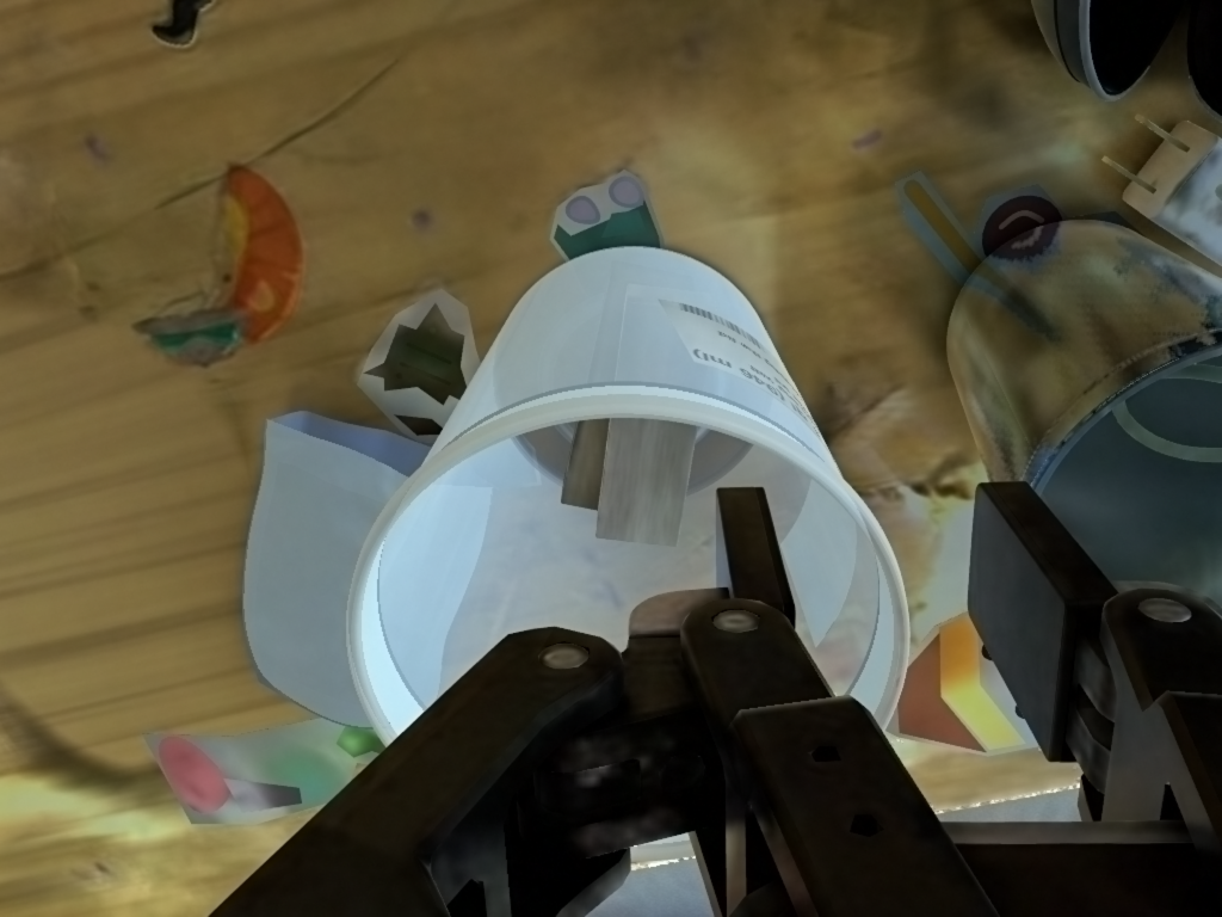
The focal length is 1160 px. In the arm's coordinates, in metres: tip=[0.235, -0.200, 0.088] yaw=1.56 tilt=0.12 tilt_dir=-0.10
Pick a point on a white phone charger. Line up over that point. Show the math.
White phone charger: pixel (1186, 186)
Where the gripper would land: (759, 201)
Offset right in the picture ≈ 0.107 m
Offset up in the picture ≈ 0.007 m
Picture right, in the arm's axes = (cos(yaw), sin(yaw)) = (cos(1.56), sin(1.56)) = (0.011, 1.000)
Picture up, in the arm's axes = (-sin(yaw), cos(yaw)) = (-1.000, 0.011)
Move = offset right × picture right + offset up × picture up = 0.107 × (0.011, 1.000) + 0.007 × (-1.000, 0.011) = (-0.006, 0.107) m
New position = tip + move = (0.235, -0.200) + (-0.006, 0.107) = (0.229, -0.093) m
Distance to move = √((-0.006)² + 0.107²) = 0.107 m
Already lined up (within 0.02 m)? 0.107 ≥ 0.02, so no
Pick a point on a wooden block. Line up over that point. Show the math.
Wooden block: pixel (662, 472)
Where the gripper would land: (759, 201)
Offset right in the picture ≈ -0.029 m
Offset up in the picture ≈ -0.069 m
Picture right, in the arm's axes = (cos(yaw), sin(yaw)) = (cos(1.56), sin(1.56)) = (0.011, 1.000)
Picture up, in the arm's axes = (-sin(yaw), cos(yaw)) = (-1.000, 0.011)
Move = offset right × picture right + offset up × picture up = -0.029 × (0.011, 1.000) + (-0.069) × (-1.000, 0.011) = (0.069, -0.030) m
New position = tip + move = (0.235, -0.200) + (0.069, -0.030) = (0.304, -0.230) m
Distance to move = √(0.069² + (-0.030)²) = 0.075 m
Already lined up (within 0.02 m)? 0.075 ≥ 0.02, so no
